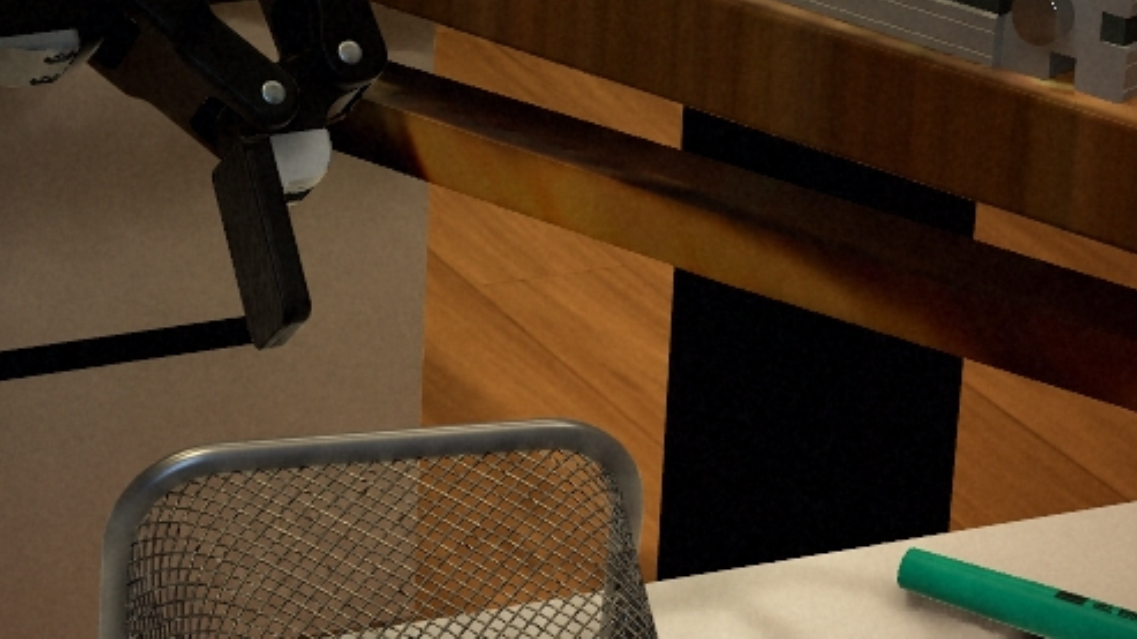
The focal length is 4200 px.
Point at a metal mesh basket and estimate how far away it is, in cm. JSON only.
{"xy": [499, 437], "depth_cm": 76.8}
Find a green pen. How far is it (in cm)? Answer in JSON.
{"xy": [946, 573], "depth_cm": 92.6}
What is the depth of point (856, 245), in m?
1.194
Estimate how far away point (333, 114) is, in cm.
83.7
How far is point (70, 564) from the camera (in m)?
2.257
